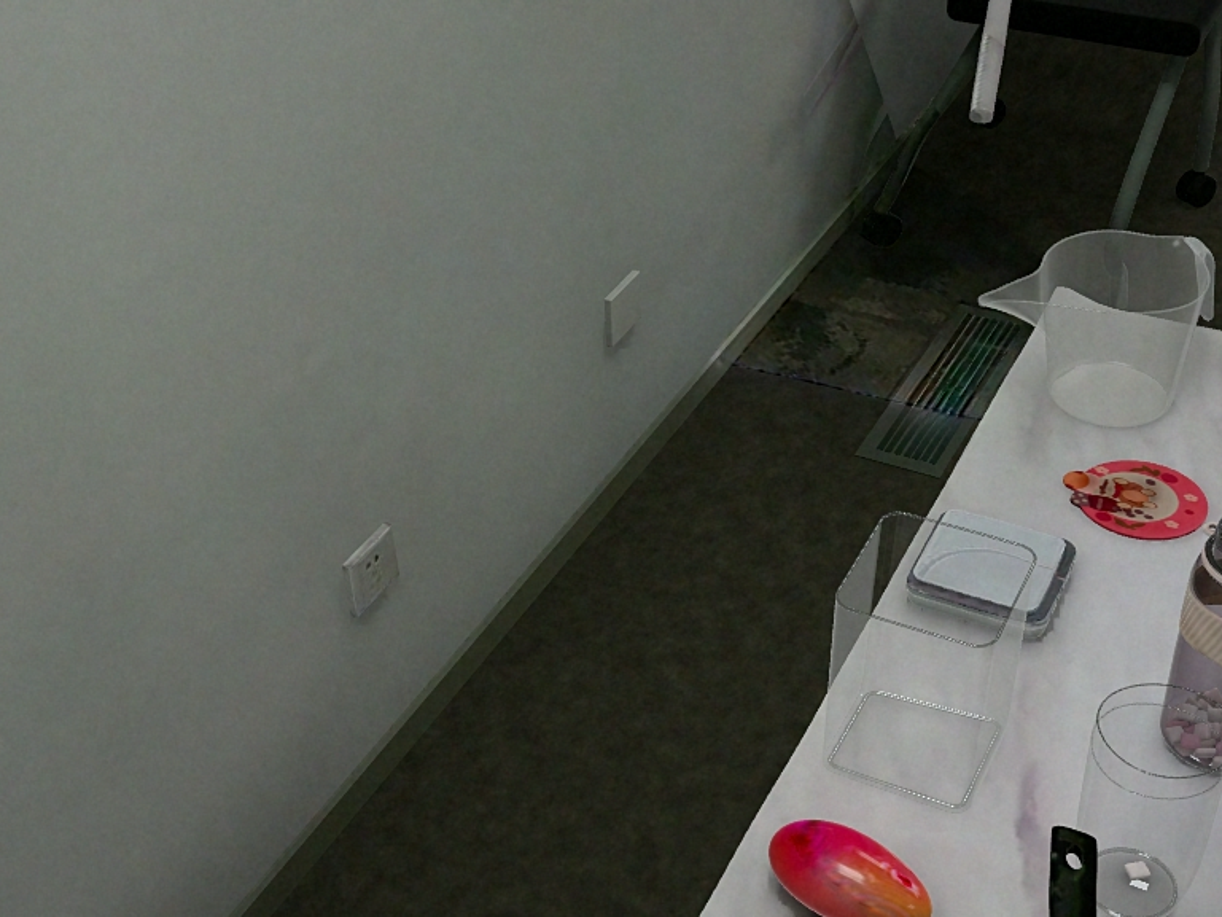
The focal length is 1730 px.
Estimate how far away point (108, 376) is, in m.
1.612
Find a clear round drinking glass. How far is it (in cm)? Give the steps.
Position in the image: (1146, 870)
Edges: (1083, 781), (1213, 823)
Span in pixels = √((1213 − 1083)² + (823 − 781)²) = 137 px
True span ≈ 8.4 cm
Depth = focal length × true span / span in pixels = 1730 × 8.4 / 137 = 106.1 cm
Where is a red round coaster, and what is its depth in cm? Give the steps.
Position in the image: (1183, 508)
Edges: (1074, 492), (1207, 507)
Span in pixels = √((1207 − 1074)² + (507 − 492)²) = 134 px
True span ≈ 11.3 cm
Depth = focal length × true span / span in pixels = 1730 × 11.3 / 134 = 145.9 cm
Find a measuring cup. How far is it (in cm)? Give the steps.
Position in the image: (1146, 300)
Edges: (1047, 374), (1208, 250)
Span in pixels = √((1208 − 1047)² + (374 − 250)²) = 203 px
True span ≈ 18.4 cm
Depth = focal length × true span / span in pixels = 1730 × 18.4 / 203 = 156.8 cm
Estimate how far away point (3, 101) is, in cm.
141.2
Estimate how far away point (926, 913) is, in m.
1.156
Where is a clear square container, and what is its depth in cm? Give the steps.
Position in the image: (891, 704)
Edges: (897, 795), (945, 522)
Span in pixels = √((945 − 897)² + (795 − 522)²) = 277 px
True span ≈ 20.4 cm
Depth = focal length × true span / span in pixels = 1730 × 20.4 / 277 = 127.4 cm
